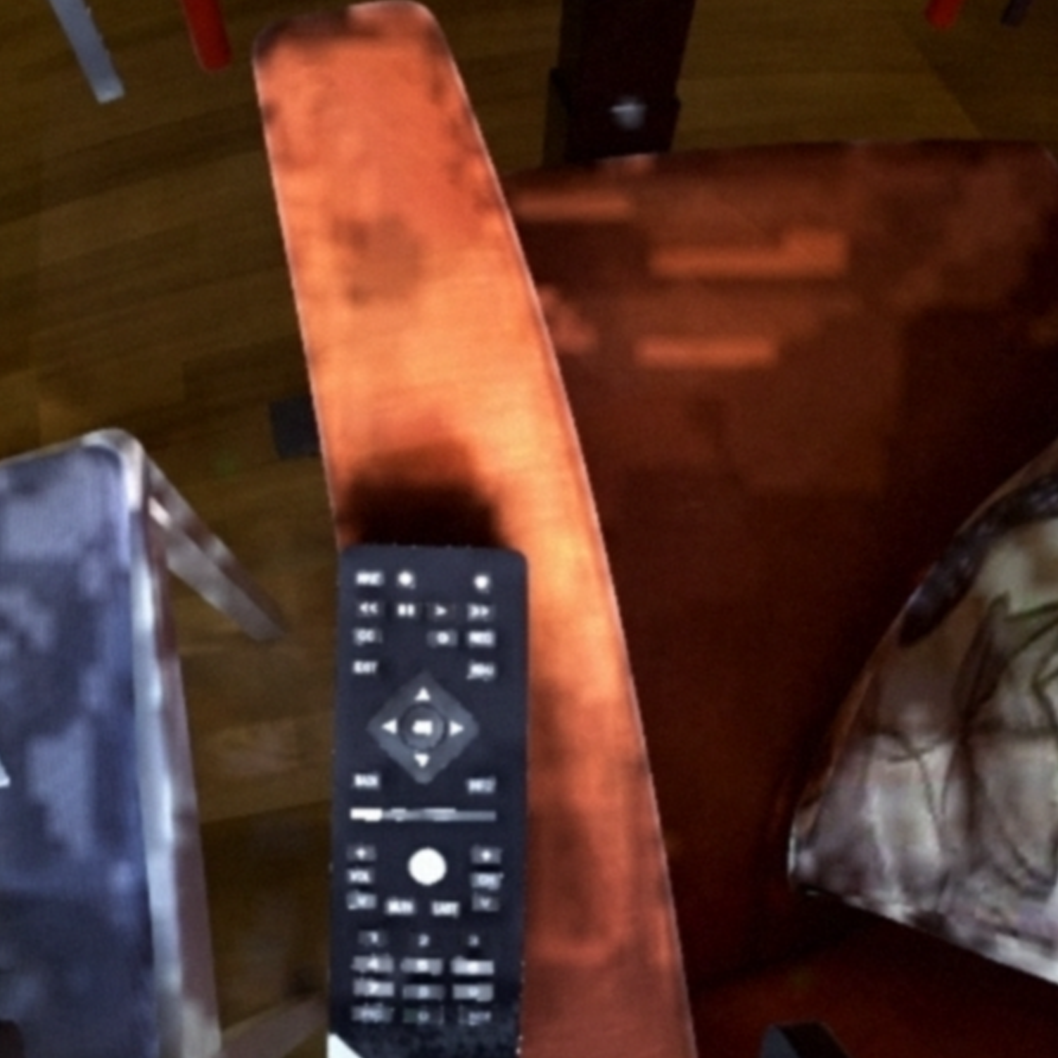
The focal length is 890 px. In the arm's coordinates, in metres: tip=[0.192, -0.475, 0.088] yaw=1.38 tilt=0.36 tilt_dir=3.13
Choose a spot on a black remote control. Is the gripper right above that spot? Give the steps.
Black remote control: at (459, 926)
Going straight down, the gripper lands at: (427, 933)
Error right in the image ≈ 0.009 m
Error up in the image ≈ 0.002 m
Image right, in the arm's axes = (cos(yaw), sin(yaw)) = (cos(1.38), sin(1.38)) = (0.190, 0.982)
Image up, in the arm's axes = (-sin(yaw), cos(yaw)) = (-0.982, 0.190)
Move = error right × image right + error up × image up = 0.009 × (0.190, 0.982) + 0.002 × (-0.982, 0.190) = (0.000, 0.009) m
New position = tip + move = (0.192, -0.475) + (0.000, 0.009) = (0.192, -0.466) m
Distance to move = √(0.000² + 0.009²) = 0.009 m
Lined up (within 0.02 m)? 0.009 < 0.02, so yes
